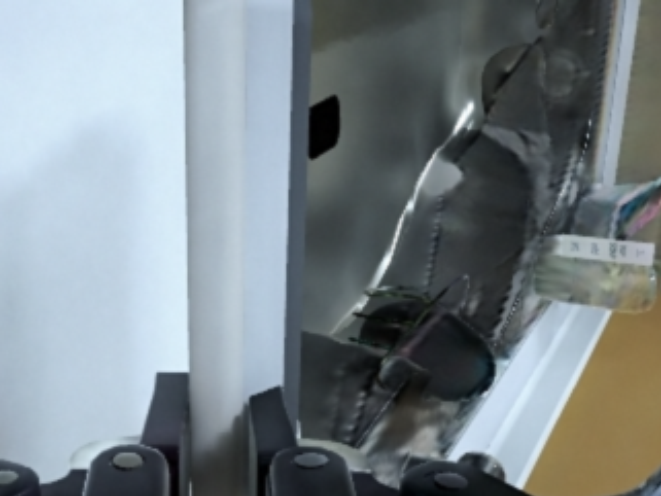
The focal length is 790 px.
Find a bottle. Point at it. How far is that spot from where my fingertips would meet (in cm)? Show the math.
Where the fingertips would meet: at (218, 417), depth ≈ 16.5 cm
Bottle: at (594, 285), depth ≈ 93.2 cm
Ahead = object depth - fingertip depth = 93.2 - 16.5 = 76.7 cm
Right of the fingertips ≈ 44.2 cm
Down from the fingertips ≈ -7.1 cm
Distance = √(ahead² + right² + down²) = √(76.7² + 44.2² + (-7.1)²) = 88.8 cm
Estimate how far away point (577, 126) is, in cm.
109.5
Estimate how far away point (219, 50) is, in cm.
12.3
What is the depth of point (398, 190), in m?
1.060
